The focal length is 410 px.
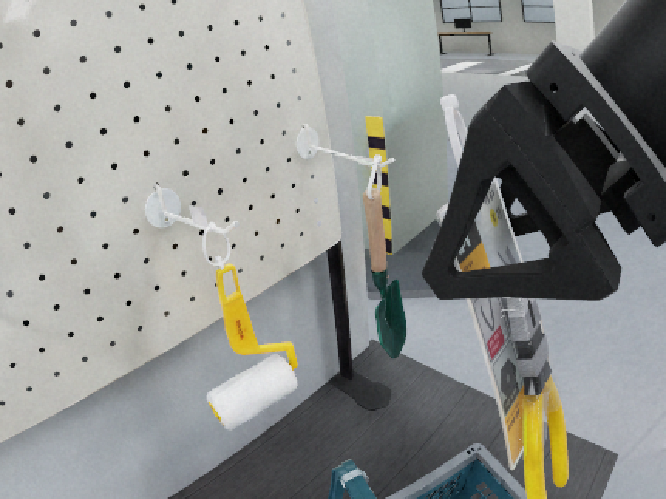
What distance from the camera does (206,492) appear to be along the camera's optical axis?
1.575ft

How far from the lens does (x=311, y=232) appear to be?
0.47 metres

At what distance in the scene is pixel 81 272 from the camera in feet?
0.92

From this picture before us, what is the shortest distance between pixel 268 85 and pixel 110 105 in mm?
157

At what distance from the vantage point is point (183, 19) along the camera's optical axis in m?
0.28

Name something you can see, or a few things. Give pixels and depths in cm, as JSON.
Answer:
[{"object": "yellow pliers", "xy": [530, 396], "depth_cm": 18.3}, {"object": "green trowel", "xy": [396, 326], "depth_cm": 48.3}, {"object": "paint roller", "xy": [244, 402], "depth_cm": 33.8}]

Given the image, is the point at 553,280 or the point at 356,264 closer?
the point at 553,280

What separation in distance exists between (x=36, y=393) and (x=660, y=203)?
15.97 inches

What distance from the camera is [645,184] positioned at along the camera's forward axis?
9.2 centimetres

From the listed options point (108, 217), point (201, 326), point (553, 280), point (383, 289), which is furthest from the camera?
point (383, 289)

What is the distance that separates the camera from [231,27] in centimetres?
32.0

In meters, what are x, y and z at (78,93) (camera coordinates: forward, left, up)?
(0.240, 0.179, 0.112)

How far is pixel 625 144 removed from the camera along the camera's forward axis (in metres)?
0.09

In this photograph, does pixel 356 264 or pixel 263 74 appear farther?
pixel 356 264

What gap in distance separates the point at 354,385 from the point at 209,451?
0.810 feet

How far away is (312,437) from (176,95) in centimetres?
48.4

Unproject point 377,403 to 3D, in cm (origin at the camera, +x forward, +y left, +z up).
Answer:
(59.9, -7.4, -23.2)

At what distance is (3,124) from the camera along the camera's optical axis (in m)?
0.20
